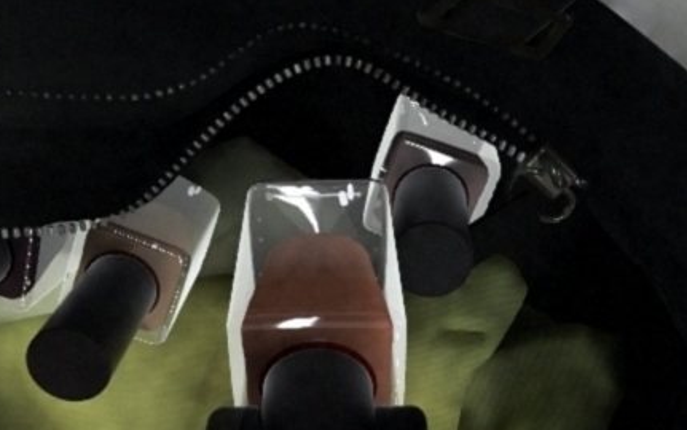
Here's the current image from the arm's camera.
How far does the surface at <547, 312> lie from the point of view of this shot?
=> 26.8 cm
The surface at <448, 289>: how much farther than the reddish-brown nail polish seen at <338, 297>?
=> 4.3 cm
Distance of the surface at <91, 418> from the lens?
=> 23.9 cm
